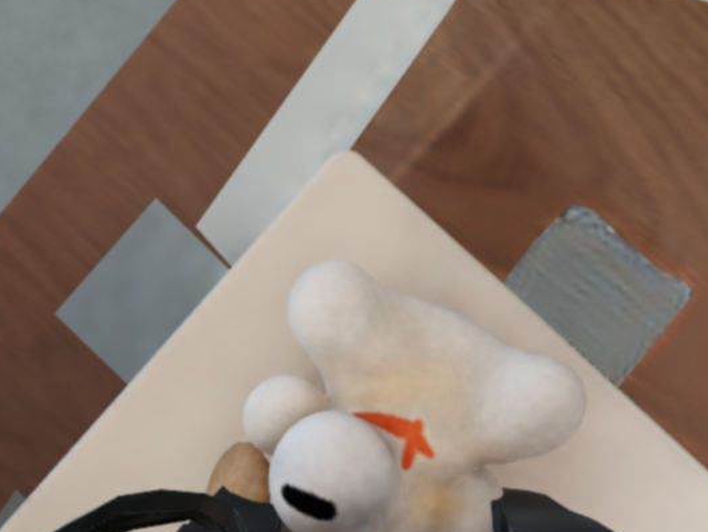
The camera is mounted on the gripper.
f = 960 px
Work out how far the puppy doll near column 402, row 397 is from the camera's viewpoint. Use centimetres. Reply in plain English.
The camera sees the puppy doll near column 402, row 397 at a depth of 16.0 centimetres.
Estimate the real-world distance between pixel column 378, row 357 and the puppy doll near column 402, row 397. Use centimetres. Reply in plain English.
A straight line from pixel column 378, row 357 to the puppy doll near column 402, row 397 would be 0.8 centimetres long.
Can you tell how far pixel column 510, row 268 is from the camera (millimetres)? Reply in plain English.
Looking through the camera, pixel column 510, row 268 is about 301 millimetres away.
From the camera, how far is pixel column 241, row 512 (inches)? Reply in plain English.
Seen from the camera, pixel column 241, row 512 lies at a depth of 6.3 inches.
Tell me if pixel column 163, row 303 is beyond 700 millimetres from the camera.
No.
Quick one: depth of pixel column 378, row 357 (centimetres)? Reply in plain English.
Seen from the camera, pixel column 378, row 357 lies at a depth of 15.9 centimetres.
